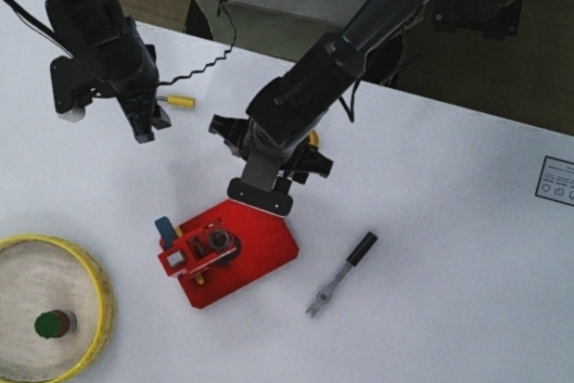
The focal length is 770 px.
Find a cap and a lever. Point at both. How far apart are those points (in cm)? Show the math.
Cap: pixel (48, 328), depth ~ 100.1 cm
Lever: pixel (359, 248), depth ~ 107.7 cm
Offset across the image ~ 42.7 cm
Depth offset = 107.7 - 100.1 = 7.6 cm
Distance = sqrt(offset across the image**2 + depth offset**2) = sqrt(42.7**2 + 7.6**2) = 43.4 cm
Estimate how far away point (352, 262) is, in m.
1.08
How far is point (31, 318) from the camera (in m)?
1.09
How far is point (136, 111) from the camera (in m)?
0.91
